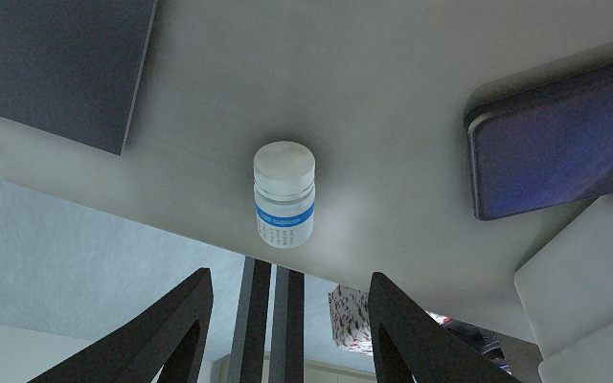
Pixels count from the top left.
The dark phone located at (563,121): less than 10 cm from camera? Nope.
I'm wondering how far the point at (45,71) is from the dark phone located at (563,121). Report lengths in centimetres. ~20.4 cm.
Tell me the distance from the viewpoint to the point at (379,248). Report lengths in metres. ~0.220 m.
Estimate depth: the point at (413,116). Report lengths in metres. ~0.148 m.
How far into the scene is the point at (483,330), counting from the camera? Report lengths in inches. ~56.5 in.
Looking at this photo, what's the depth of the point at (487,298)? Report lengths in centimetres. ~27.0 cm.
